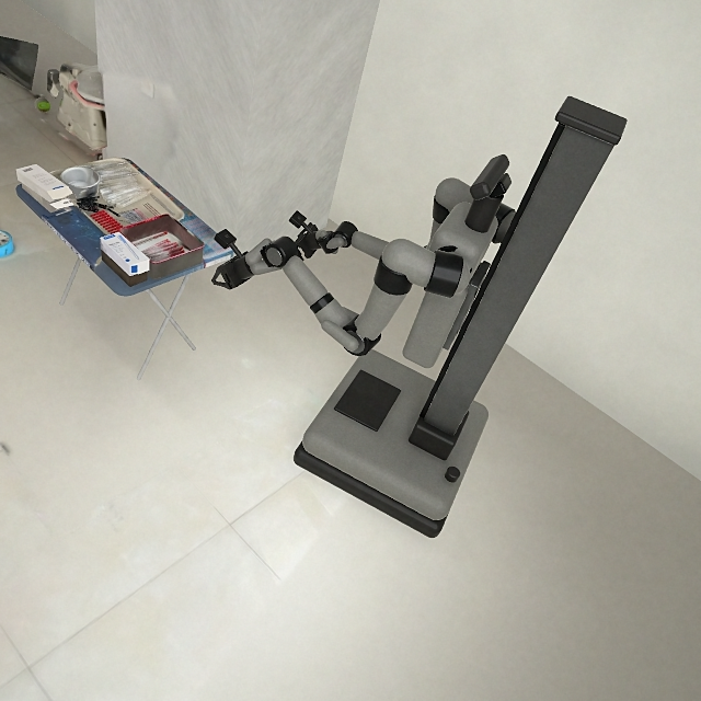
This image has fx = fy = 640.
farther one between the white pen box at (118, 250) and the beige tray at (144, 182): The beige tray.
farther one between the tin box at (175, 263) and the point at (590, 112): The tin box at (175, 263).
farther one between the white pen boxes at (41, 180) and the point at (359, 352): The white pen boxes at (41, 180).
farther one between the silver round pot at (89, 185) and the point at (0, 252): The point at (0, 252).
farther one between the point at (495, 194) and the point at (108, 182): The point at (108, 182).
